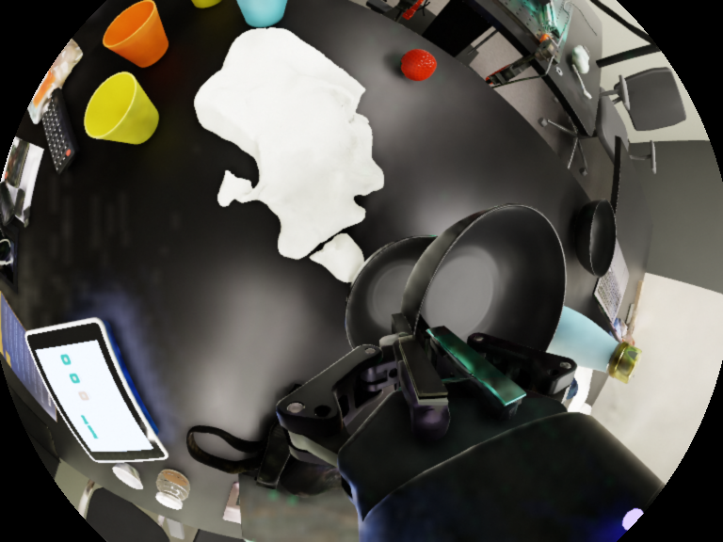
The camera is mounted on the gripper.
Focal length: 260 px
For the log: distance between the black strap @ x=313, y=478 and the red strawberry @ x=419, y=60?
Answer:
Around 61.4 cm, point to point.
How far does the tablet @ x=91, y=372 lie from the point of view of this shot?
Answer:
I'd say 19.9 cm.
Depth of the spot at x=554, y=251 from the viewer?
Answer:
18.7 cm from the camera.
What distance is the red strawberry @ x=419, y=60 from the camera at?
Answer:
I'd say 23.9 cm.
